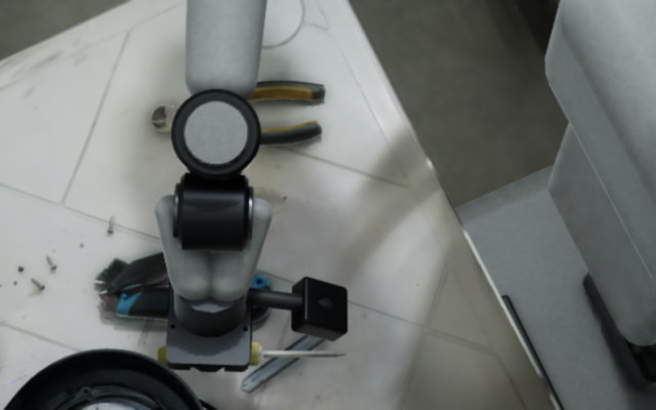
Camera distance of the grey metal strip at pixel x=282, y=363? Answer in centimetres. 125.3
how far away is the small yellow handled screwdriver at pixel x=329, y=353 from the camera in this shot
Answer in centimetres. 119.0
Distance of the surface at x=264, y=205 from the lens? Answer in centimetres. 104.1
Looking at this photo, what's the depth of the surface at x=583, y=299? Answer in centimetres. 176.2
